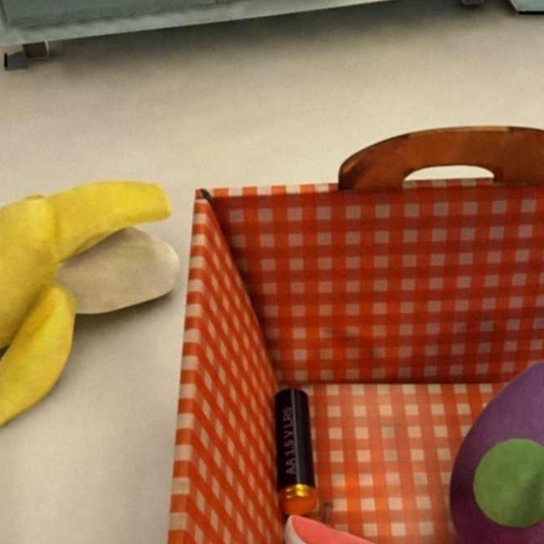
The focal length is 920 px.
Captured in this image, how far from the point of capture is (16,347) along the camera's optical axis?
0.373 meters

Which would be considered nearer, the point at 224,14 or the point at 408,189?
the point at 408,189

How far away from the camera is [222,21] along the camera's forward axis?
59.5 cm

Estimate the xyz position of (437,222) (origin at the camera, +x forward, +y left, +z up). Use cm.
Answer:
(33.4, -6.0, 1.8)

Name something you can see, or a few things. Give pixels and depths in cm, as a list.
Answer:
- yellow toy banana (34, 304): 37.5 cm
- battery (289, 446): 34.1 cm

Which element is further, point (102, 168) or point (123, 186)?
point (102, 168)

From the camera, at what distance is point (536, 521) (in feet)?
0.894

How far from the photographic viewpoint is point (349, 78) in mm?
548

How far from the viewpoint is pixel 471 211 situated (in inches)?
13.06

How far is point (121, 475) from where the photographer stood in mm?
365

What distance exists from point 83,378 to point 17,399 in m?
0.030

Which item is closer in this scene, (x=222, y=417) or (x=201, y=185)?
(x=222, y=417)

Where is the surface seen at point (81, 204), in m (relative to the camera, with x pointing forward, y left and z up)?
(0.383, 0.078, 0.028)

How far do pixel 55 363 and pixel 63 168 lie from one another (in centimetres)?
14.8

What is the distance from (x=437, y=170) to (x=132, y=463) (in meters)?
0.228

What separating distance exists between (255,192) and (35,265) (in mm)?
103

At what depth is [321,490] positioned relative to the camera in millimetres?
342

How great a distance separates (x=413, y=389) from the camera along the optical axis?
1.225 feet
